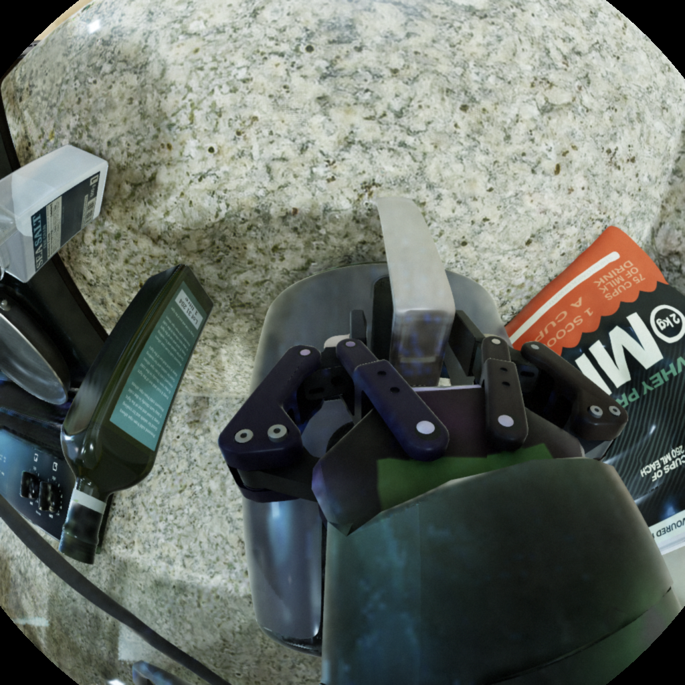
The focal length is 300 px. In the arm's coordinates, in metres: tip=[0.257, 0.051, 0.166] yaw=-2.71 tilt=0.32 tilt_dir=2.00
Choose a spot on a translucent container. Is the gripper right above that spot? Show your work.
Translucent container: pixel (57, 211)
Going straight down, the gripper lands at: (384, 222)
Gap right in the image ≈ -0.279 m
Gap up in the image ≈ 0.090 m
Image right, in the arm's axes = (cos(yaw), sin(yaw)) = (cos(-2.71), sin(-2.71)) = (-0.908, -0.418)
Image up, in the arm's axes = (-sin(yaw), cos(yaw)) = (0.418, -0.908)
Move = gap right × image right + gap up × image up = -0.279 × (-0.908, -0.418) + 0.090 × (0.418, -0.908) = (0.291, 0.035) m
Goal = tip + move = (0.257, 0.051) + (0.291, 0.035) = (0.548, 0.086) m
Length of the move = √(0.291² + 0.035²) = 0.293 m
Lined up (within 0.02 m)? 0.293 ≥ 0.02, so no
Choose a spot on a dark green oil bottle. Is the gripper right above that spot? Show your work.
Dark green oil bottle: pixel (158, 329)
Going straight down, the gripper lands at: (384, 222)
Gap right in the image ≈ -0.209 m
Gap up in the image ≈ -0.043 m
Image right, in the arm's axes = (cos(yaw), sin(yaw)) = (cos(-2.71), sin(-2.71)) = (-0.908, -0.418)
Image up, in the arm's axes = (-sin(yaw), cos(yaw)) = (0.418, -0.908)
Move = gap right × image right + gap up × image up = -0.209 × (-0.908, -0.418) + (-0.043) × (0.418, -0.908) = (0.172, 0.126) m
Goal = tip + move = (0.257, 0.051) + (0.172, 0.126) = (0.429, 0.177) m
Length of the move = √(0.172² + 0.126²) = 0.213 m
Lined up (within 0.02 m)? 0.213 ≥ 0.02, so no
